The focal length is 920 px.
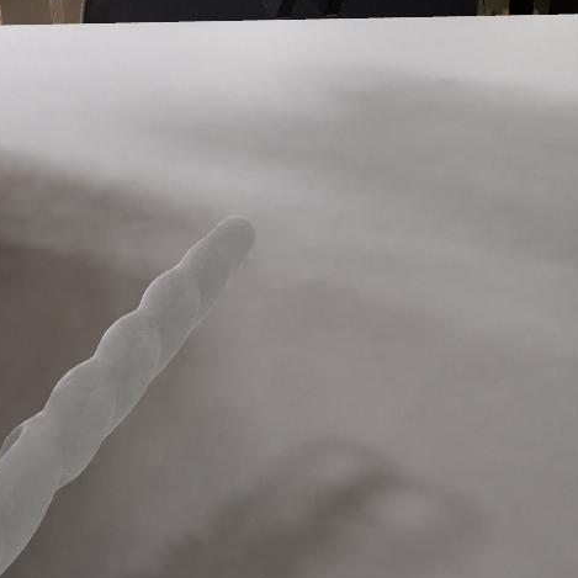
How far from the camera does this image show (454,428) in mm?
200

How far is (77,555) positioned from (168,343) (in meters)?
0.04

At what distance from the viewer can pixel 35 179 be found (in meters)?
0.38

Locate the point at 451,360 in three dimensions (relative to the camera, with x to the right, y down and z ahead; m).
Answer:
(0.040, 0.018, 0.229)

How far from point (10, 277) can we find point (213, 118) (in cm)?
23.0

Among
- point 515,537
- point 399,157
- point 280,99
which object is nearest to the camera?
point 515,537

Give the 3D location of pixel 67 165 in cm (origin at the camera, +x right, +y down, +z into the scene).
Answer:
(-9.7, -5.4, 39.7)

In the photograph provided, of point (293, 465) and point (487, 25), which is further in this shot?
point (487, 25)

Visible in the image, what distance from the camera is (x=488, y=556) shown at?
0.16 m

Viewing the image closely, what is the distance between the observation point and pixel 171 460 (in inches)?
7.37

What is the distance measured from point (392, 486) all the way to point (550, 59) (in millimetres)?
562

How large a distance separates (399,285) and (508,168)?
146 mm

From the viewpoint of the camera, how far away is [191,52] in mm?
707

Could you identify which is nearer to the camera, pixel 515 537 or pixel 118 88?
pixel 515 537

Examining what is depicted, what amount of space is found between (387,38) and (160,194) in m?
0.47

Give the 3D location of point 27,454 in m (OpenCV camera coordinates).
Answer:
(-0.036, 0.022, 0.125)

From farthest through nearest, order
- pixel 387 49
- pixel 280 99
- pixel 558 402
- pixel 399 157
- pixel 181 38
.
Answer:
1. pixel 181 38
2. pixel 387 49
3. pixel 280 99
4. pixel 399 157
5. pixel 558 402

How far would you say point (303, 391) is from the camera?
21.4 centimetres

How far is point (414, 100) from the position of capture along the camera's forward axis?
0.53 metres

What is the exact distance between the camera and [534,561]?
0.525 feet

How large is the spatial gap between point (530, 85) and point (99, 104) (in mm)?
267

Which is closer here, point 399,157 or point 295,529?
point 295,529

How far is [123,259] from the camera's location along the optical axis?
0.959 ft
